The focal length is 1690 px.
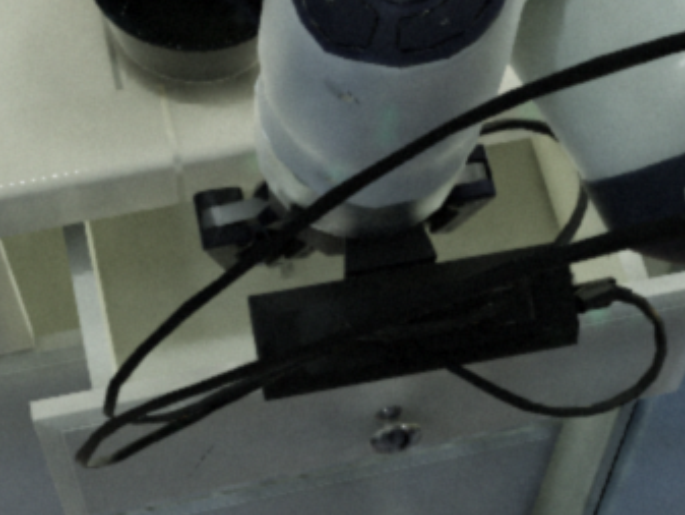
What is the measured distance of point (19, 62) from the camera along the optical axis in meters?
0.892

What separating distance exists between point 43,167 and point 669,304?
33.5cm

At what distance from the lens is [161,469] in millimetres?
944

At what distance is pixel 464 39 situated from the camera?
531mm

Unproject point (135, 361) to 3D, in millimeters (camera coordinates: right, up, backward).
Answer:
(-66, -33, -544)

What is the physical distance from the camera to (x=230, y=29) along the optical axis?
0.900m

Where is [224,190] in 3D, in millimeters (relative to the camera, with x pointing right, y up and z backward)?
(-53, 30, -774)

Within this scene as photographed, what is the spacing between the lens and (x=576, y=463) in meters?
1.369

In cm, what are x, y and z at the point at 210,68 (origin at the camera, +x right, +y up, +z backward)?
(-6.7, 9.5, -86.6)

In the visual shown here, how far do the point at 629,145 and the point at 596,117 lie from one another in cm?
1.6

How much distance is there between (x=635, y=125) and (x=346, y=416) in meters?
0.400

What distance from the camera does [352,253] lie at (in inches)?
27.06

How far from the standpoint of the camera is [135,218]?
105.3 centimetres

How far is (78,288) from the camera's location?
0.921 meters

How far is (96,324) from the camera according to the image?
2.990 ft
